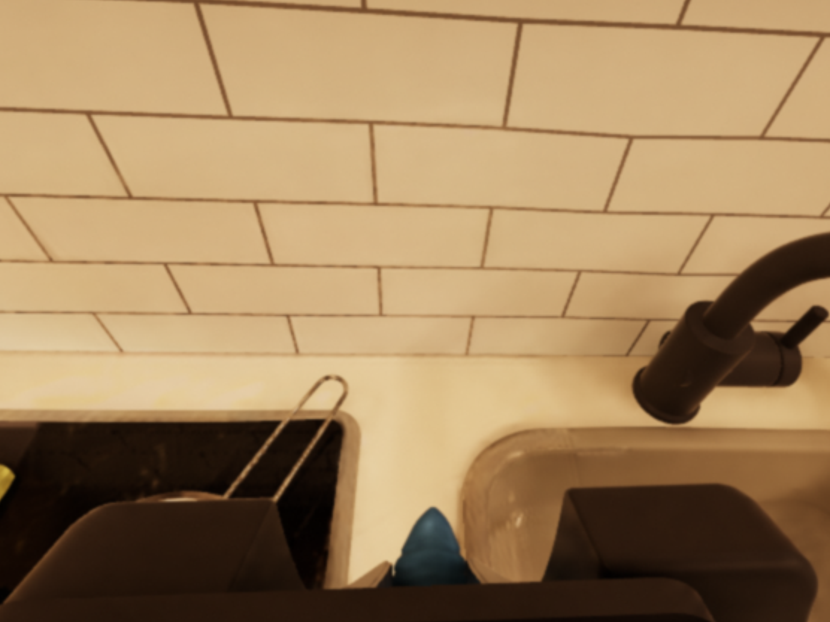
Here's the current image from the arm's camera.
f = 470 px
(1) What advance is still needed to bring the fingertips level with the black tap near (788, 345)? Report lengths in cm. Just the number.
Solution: 9.2
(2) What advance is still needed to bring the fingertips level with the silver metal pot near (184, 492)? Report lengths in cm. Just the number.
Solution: 4.6
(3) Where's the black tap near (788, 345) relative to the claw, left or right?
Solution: right
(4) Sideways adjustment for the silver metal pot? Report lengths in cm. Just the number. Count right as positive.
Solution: -9.6
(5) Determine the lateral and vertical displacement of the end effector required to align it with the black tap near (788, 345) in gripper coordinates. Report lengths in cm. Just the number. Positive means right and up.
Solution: [17.5, 2.9]
